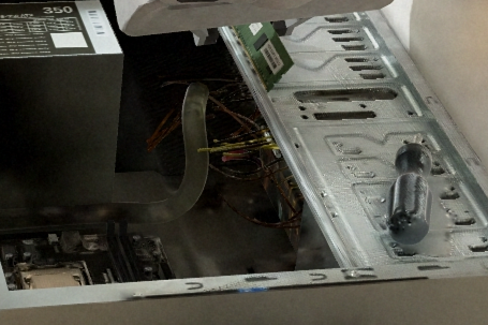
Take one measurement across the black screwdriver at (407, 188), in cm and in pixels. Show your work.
Real size ≈ 2.7 cm
Opposite edges: (389, 187), (431, 190)
Size in the image = sqrt((431 - 389)^2 + (190 - 187)^2) = 42 px
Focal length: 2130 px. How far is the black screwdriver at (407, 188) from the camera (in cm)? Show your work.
Distance from the camera = focal length * real size / size in the image = 2130 * 2.7 / 42 = 136.9 cm
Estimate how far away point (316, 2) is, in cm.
149.6
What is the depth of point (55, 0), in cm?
160.2
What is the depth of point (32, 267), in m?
1.565
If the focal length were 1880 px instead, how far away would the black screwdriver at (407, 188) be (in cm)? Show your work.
Distance from the camera = focal length * real size / size in the image = 1880 * 2.7 / 42 = 120.9 cm
